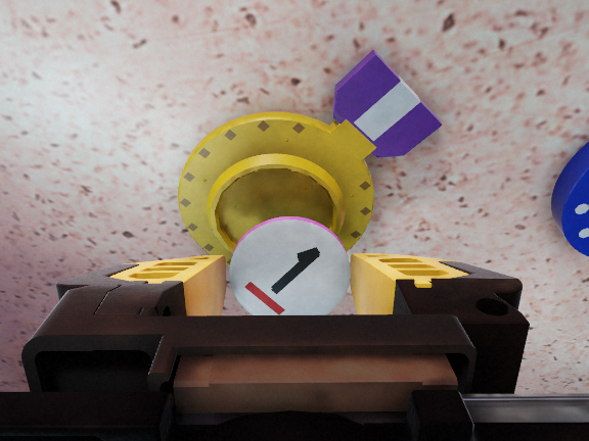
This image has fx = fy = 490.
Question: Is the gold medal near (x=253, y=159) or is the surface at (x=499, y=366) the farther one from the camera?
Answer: gold medal near (x=253, y=159)

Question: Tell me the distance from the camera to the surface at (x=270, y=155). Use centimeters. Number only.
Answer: 16.3

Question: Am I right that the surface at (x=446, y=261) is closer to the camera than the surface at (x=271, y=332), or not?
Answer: No.

